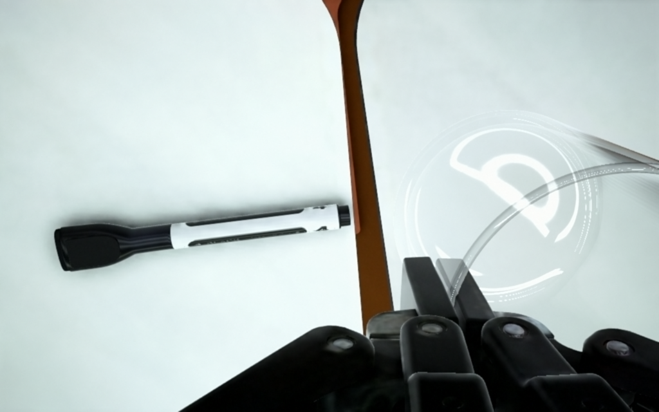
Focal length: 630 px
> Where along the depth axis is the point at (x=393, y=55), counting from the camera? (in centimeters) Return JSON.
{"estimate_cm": 25.6}
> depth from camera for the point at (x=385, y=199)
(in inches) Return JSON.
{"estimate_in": 10.9}
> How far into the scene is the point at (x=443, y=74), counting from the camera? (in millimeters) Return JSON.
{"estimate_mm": 260}
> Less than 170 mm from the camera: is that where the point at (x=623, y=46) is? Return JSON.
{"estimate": false}
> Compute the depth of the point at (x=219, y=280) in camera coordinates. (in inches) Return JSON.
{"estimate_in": 11.1}
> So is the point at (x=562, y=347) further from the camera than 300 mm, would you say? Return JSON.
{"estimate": false}
